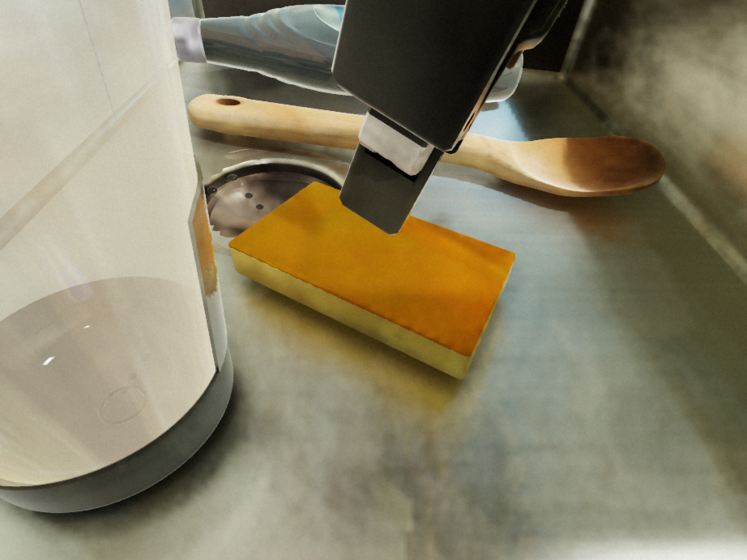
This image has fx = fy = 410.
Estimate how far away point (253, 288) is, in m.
0.195
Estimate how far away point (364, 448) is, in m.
0.144
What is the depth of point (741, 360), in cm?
19.3
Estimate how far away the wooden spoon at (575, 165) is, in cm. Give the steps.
True size ~ 14.2 cm
Edges: (444, 162), (665, 168)
Apparent size = sqrt((665 - 444)**2 + (168 - 162)**2) = 221 px
Depth = focal length * true size / apparent size = 410 * 14.2 / 221 = 26.3 cm
